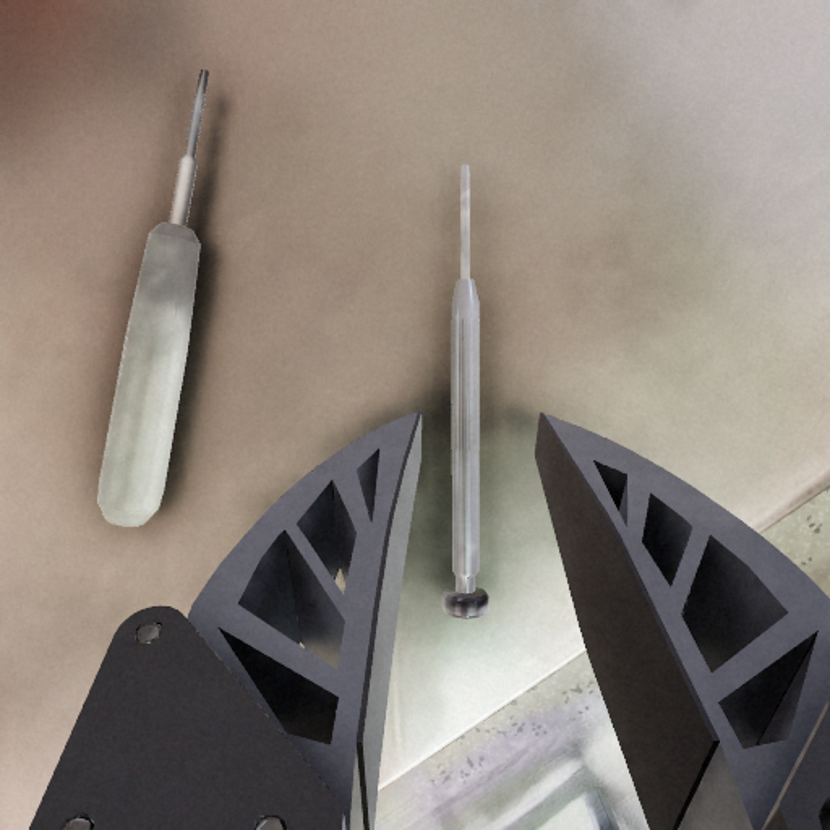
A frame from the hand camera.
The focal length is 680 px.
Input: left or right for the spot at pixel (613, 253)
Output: Right.
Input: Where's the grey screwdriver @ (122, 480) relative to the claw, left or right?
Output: Left.
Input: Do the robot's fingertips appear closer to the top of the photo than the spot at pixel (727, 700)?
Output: Yes.
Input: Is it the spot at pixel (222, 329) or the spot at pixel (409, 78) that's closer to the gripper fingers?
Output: The spot at pixel (222, 329).
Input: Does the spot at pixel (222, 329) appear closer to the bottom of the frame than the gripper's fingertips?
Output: No.
